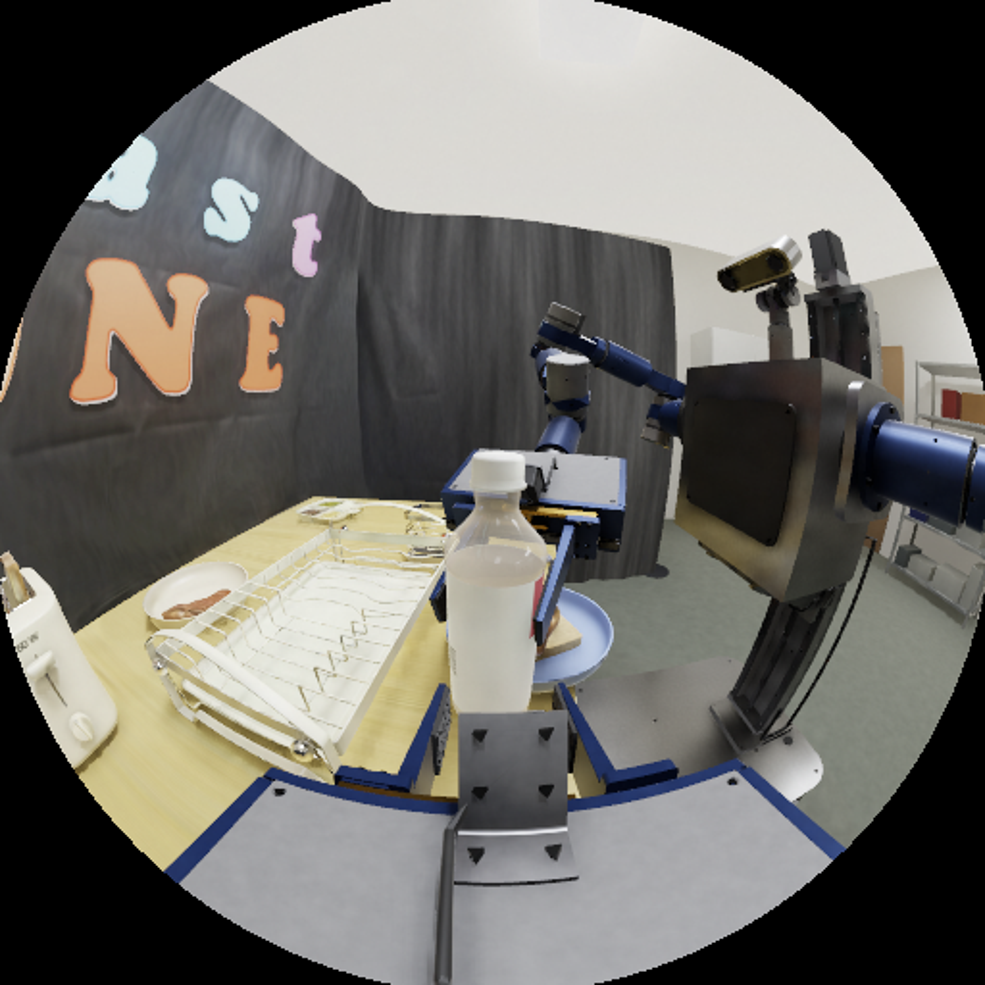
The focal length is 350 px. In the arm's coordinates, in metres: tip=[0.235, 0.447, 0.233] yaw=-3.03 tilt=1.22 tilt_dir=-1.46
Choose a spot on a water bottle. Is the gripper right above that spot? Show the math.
Water bottle: at (505, 649)
Where the gripper would land: (498, 802)
Gap right in the image ≈ 0.003 m
Gap up in the image ≈ 0.029 m
Image right, in the arm's axes = (cos(yaw), sin(yaw)) = (cos(-3.03), sin(-3.03)) = (-0.994, -0.111)
Image up, in the arm's axes = (-sin(yaw), cos(yaw)) = (0.111, -0.994)
Move = gap right * image right + gap up * image up = 0.003 * (-0.994, -0.111) + 0.029 * (0.111, -0.994) = (0.000, -0.029) m
Goal = tip + move = (0.235, 0.447) + (0.000, -0.029) = (0.235, 0.418) m
Distance to move = sqrt(0.000^2 + (-0.029)^2) = 0.029 m
Lined up (within 0.02 m)? 0.029 >= 0.02, so no
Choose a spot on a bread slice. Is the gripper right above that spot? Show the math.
Bread slice: at (570, 635)
Where the gripper would land: (498, 802)
Gap right in the image ≈ 0.094 m
Gap up in the image ≈ 0.211 m
Image right, in the arm's axes = (cos(yaw), sin(yaw)) = (cos(-3.03), sin(-3.03)) = (-0.994, -0.111)
Image up, in the arm's axes = (-sin(yaw), cos(yaw)) = (0.111, -0.994)
Move = gap right * image right + gap up * image up = 0.094 * (-0.994, -0.111) + 0.211 * (0.111, -0.994) = (-0.070, -0.220) m
Goal = tip + move = (0.235, 0.447) + (-0.070, -0.220) = (0.165, 0.227) m
Distance to move = sqrt((-0.070)^2 + (-0.220)^2) = 0.231 m
Lined up (within 0.02 m)? 0.231 >= 0.02, so no
